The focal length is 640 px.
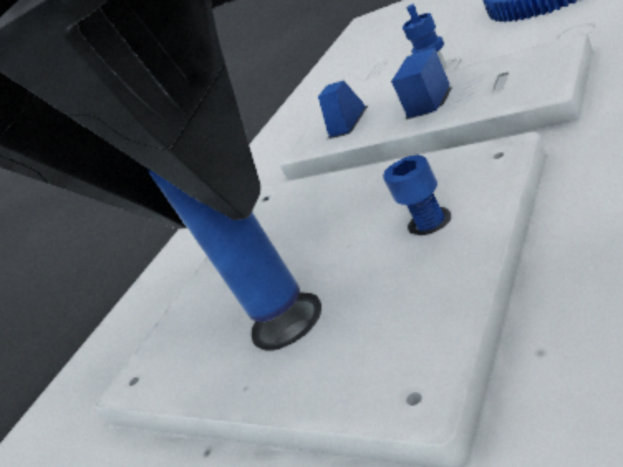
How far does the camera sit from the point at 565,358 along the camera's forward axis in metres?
0.14

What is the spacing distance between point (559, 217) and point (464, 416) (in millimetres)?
70

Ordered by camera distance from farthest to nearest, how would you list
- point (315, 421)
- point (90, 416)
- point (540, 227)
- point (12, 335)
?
point (12, 335), point (90, 416), point (540, 227), point (315, 421)

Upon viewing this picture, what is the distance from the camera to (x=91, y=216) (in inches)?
15.13

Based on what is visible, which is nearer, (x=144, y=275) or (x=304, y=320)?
(x=304, y=320)

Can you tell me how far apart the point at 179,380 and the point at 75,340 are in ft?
0.34

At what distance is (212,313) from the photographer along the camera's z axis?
0.20 meters

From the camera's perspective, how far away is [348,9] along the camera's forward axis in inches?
19.76

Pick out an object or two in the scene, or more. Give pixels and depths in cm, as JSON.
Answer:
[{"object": "small blue cylinder", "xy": [408, 178], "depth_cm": 17.1}, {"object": "blue peg", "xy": [234, 244], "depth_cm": 15.6}]

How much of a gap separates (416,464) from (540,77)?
148 millimetres

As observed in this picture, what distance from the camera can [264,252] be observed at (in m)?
0.16

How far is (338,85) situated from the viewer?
0.863ft

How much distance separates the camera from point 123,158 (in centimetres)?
14.9

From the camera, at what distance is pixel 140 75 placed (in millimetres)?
110

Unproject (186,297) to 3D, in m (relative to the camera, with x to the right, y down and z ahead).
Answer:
(-0.042, 0.021, 0.214)

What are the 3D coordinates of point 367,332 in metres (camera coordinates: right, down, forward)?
(0.013, 0.024, 0.159)

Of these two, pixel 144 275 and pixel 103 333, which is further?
pixel 144 275

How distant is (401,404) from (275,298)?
0.144ft
